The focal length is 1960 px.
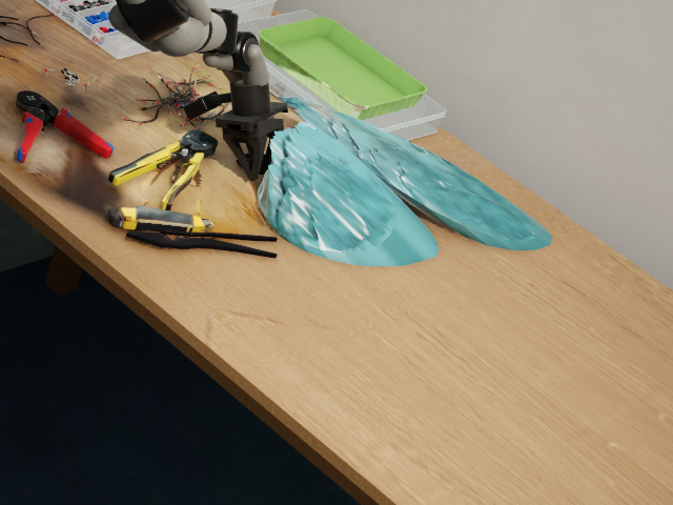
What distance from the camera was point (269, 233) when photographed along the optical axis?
2.800 metres

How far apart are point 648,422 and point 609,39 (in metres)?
0.648

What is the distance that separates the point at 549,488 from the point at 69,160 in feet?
2.756

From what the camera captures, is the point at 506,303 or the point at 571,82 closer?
the point at 506,303

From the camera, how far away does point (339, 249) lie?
279.6 cm

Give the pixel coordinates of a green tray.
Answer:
(314, 56)

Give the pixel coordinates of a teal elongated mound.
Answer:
[416, 169]

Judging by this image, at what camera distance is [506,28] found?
10.283 ft

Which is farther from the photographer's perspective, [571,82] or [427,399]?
[571,82]

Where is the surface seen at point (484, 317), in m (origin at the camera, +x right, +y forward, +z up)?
(0.210, 2.785, -0.092)

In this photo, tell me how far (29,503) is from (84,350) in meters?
0.459

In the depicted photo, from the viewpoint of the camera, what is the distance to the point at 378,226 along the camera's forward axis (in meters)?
2.840

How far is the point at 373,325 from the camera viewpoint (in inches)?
105.68

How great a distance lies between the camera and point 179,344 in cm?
265.6

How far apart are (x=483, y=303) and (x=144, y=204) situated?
0.504 metres

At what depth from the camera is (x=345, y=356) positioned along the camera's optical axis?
2604 millimetres

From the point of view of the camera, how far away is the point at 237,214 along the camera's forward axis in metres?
2.816

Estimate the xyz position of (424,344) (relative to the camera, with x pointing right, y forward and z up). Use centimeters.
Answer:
(12.0, 268.3, -12.6)

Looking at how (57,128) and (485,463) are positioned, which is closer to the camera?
(485,463)
